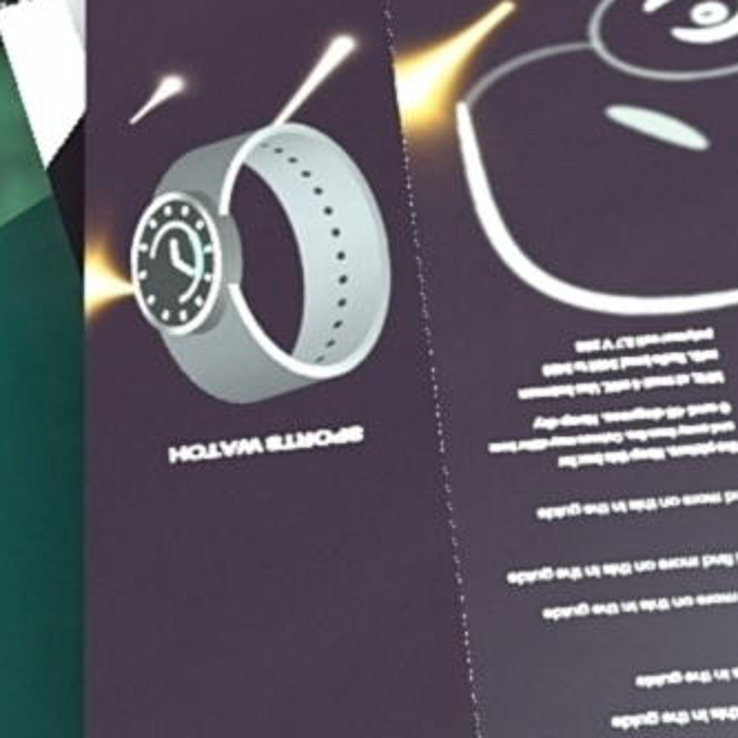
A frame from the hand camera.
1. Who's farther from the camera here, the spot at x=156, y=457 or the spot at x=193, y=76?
The spot at x=193, y=76
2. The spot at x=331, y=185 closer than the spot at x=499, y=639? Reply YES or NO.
NO
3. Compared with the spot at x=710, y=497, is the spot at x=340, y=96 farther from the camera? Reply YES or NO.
YES
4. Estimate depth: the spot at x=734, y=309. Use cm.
16.9 centimetres
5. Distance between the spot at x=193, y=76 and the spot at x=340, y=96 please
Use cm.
1.9 centimetres
